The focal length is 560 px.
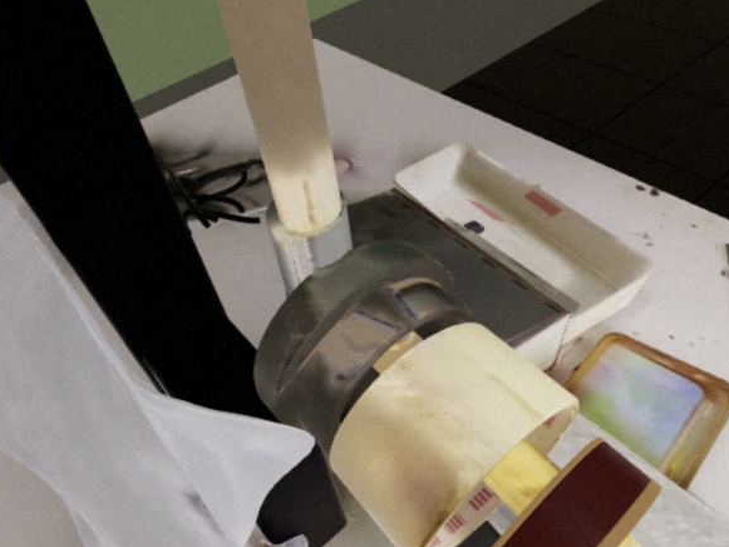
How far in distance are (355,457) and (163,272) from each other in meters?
0.122

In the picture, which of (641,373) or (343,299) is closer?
(343,299)

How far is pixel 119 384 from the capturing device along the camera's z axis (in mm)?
141

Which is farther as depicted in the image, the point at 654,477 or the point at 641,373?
the point at 641,373

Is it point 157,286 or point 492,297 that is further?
point 492,297

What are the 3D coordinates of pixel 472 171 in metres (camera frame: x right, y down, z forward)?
(0.103, -0.098, 0.538)

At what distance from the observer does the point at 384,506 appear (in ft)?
0.623

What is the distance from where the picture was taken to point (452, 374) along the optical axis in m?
0.190

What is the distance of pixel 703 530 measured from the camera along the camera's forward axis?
26.6 cm

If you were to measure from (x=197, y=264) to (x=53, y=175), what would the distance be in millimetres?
78

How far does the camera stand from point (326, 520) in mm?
310

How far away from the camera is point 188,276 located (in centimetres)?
26.2

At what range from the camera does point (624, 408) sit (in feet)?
1.211

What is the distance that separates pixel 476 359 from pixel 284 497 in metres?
0.128

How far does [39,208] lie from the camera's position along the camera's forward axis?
0.659ft

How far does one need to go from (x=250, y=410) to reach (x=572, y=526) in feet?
0.439

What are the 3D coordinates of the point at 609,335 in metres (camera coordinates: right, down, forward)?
(0.174, 0.044, 0.400)

